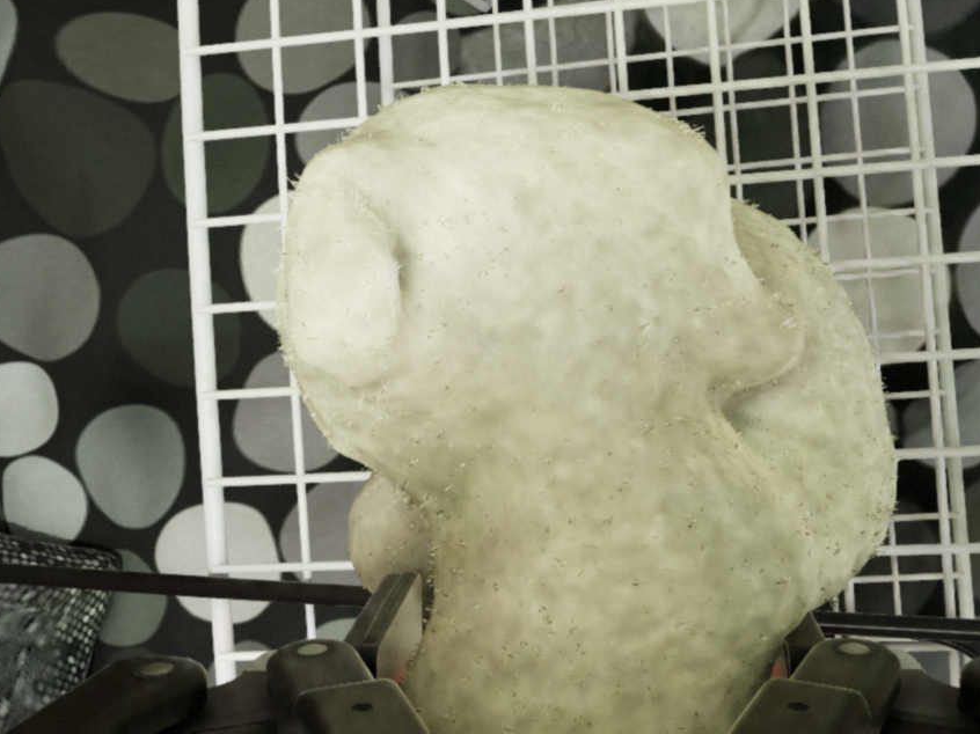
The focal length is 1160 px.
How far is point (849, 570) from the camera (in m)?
0.176
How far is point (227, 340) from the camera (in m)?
0.731
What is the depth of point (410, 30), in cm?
34.7
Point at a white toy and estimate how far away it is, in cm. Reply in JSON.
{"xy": [646, 468], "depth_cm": 16.0}
